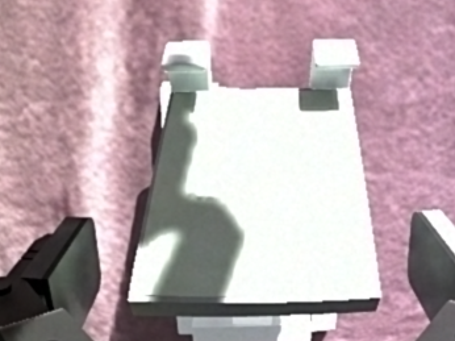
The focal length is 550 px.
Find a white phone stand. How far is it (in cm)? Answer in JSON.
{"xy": [268, 212], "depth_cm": 14.6}
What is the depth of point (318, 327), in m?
0.220
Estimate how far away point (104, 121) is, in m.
0.206
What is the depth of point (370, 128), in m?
0.212
